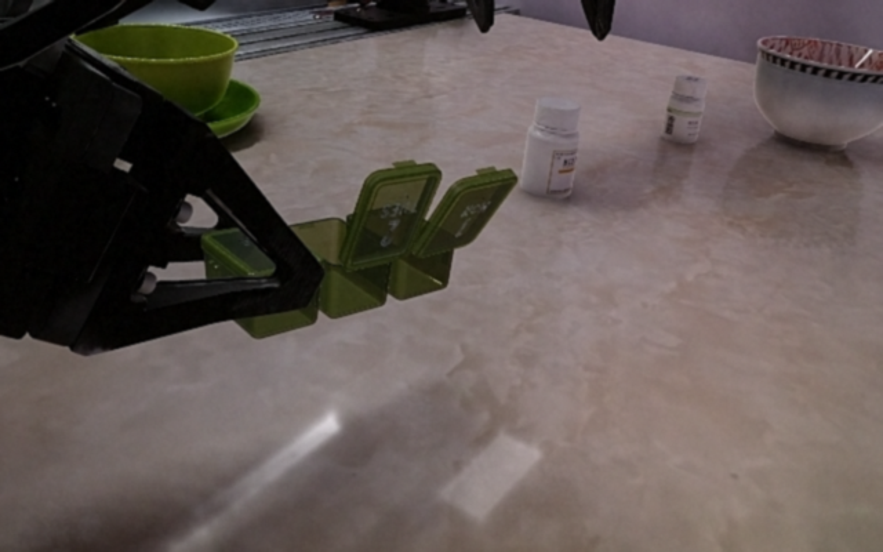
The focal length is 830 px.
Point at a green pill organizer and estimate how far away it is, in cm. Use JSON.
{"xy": [362, 276], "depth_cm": 29.0}
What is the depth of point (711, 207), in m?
0.551
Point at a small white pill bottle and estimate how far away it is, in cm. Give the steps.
Pixel: (682, 117)
Edges: (677, 141), (687, 96)
Apparent size = sqrt((687 - 677)^2 + (141 - 96)^2) = 46 px
True size ≈ 3.6 cm
Depth = focal length * true size / apparent size = 830 * 3.6 / 46 = 65.0 cm
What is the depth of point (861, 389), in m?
0.367
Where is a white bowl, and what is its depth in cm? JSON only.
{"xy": [798, 117], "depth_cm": 66.8}
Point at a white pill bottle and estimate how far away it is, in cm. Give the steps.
Pixel: (553, 164)
Edges: (544, 198), (555, 128)
Apparent size = sqrt((555 - 544)^2 + (198 - 128)^2) = 71 px
True size ≈ 4.5 cm
Depth = focal length * true size / apparent size = 830 * 4.5 / 71 = 52.6 cm
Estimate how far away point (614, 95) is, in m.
0.795
